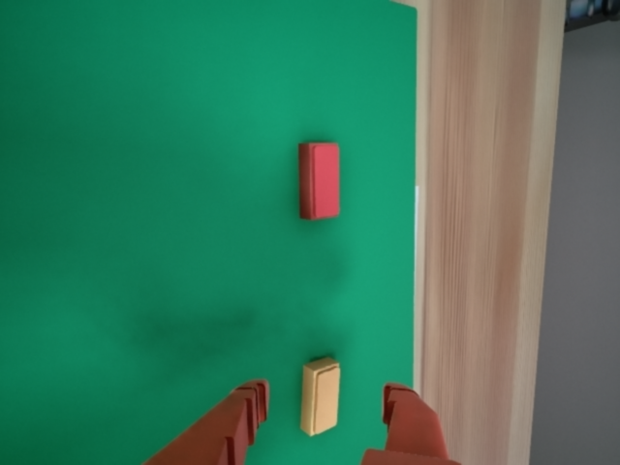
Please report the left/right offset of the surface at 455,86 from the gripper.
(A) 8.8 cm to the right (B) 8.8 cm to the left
(A) 8.8 cm to the right

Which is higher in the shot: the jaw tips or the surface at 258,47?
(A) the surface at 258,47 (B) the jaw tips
(A) the surface at 258,47

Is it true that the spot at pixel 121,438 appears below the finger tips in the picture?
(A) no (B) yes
(B) yes

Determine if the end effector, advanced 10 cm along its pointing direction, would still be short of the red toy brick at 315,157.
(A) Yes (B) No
(B) No

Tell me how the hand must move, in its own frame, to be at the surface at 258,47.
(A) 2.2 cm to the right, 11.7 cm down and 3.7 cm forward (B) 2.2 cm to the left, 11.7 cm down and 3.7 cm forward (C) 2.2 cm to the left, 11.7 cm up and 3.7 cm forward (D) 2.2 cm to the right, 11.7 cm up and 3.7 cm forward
(C) 2.2 cm to the left, 11.7 cm up and 3.7 cm forward

